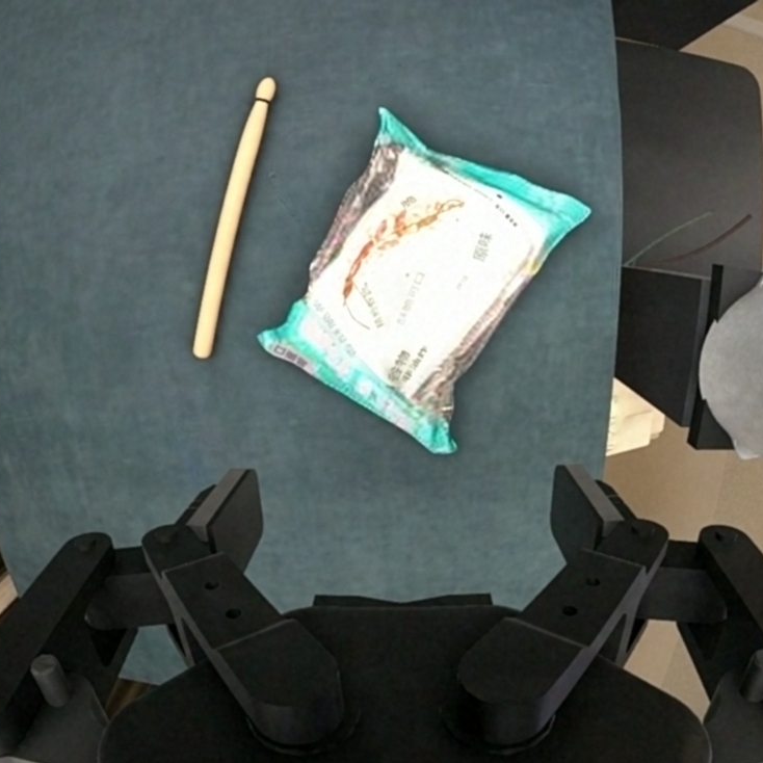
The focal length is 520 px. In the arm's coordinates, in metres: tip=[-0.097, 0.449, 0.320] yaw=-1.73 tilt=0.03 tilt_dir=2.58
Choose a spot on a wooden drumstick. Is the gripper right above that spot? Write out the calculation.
Wooden drumstick: at (257, 128)
Going straight down, the gripper lands at: (412, 341)
Error right in the picture ≈ -0.121 m
Error up in the picture ≈ 0.171 m
Picture right, in the arm's axes = (cos(yaw), sin(yaw)) = (cos(-1.73), sin(-1.73)) = (-0.159, -0.987)
Picture up, in the arm's axes = (-sin(yaw), cos(yaw)) = (0.987, -0.159)
Move = error right * picture right + error up * picture up = -0.121 * (-0.159, -0.987) + 0.171 * (0.987, -0.159) = (0.188, 0.092) m
Goal = tip + move = (-0.097, 0.449) + (0.188, 0.092) = (0.091, 0.541) m
Distance to move = sqrt(0.188^2 + 0.092^2) = 0.209 m
Lined up (within 0.02 m)? 0.209 >= 0.02, so no
